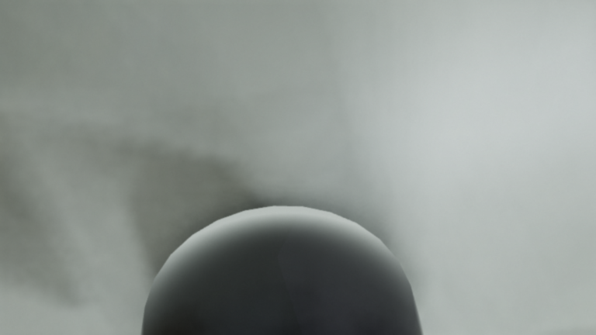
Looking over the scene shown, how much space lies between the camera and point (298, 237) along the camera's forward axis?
7.1 centimetres

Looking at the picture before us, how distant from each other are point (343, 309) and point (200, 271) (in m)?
0.020

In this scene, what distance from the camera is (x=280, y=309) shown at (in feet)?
0.200

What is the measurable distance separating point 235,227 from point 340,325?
0.075 feet

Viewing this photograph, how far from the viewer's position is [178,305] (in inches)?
2.58

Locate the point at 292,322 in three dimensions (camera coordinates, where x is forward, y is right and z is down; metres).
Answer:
(0.060, -0.001, 0.018)

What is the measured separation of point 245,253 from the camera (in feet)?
0.221

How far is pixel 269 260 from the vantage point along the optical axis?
0.210ft

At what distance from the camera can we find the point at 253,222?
7.6 cm

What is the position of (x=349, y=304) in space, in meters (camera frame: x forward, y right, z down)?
(0.063, 0.006, 0.017)

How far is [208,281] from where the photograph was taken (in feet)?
0.217

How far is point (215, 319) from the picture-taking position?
0.203 ft

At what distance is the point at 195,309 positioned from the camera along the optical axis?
0.210 ft

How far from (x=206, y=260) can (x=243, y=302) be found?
1.0cm

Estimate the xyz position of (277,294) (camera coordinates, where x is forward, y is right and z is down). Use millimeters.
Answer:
(62, -2, 15)
